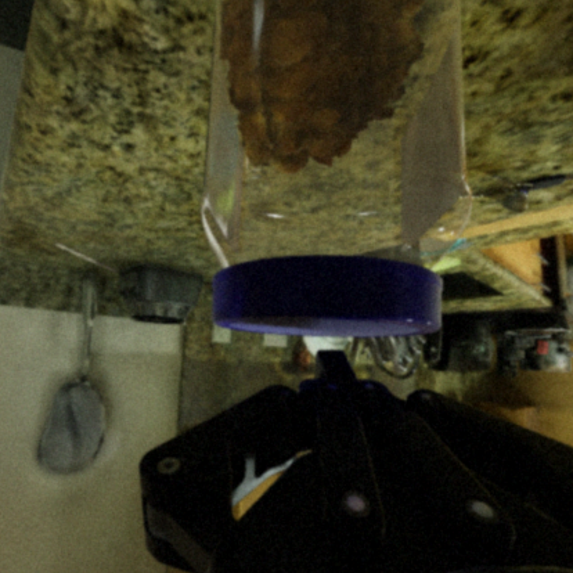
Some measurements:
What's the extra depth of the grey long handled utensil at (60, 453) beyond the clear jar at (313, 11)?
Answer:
0.571 meters, approximately.
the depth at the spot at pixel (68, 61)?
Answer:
The camera is 0.228 meters from the spot at pixel (68, 61).
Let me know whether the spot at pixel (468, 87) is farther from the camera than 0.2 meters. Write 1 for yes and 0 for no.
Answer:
1
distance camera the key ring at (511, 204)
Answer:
Somewhere near 0.406 meters.
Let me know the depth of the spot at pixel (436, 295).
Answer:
It's about 0.147 meters away.
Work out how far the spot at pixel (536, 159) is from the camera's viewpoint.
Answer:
Maybe 0.335 meters.
